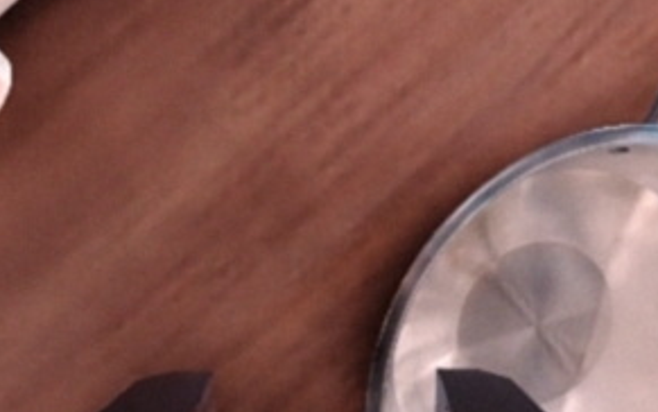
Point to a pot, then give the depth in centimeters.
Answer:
(652, 286), 16.1 centimeters

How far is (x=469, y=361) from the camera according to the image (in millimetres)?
158

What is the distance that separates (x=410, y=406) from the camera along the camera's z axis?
0.149 meters

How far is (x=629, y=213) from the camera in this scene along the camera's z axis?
0.503 ft

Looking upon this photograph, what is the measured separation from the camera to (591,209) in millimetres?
153

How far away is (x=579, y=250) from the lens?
0.520ft

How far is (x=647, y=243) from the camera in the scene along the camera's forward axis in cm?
15.7

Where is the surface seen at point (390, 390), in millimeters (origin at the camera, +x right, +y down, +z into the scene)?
(13, 36, 141)

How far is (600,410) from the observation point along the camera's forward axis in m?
0.166

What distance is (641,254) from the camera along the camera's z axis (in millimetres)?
159
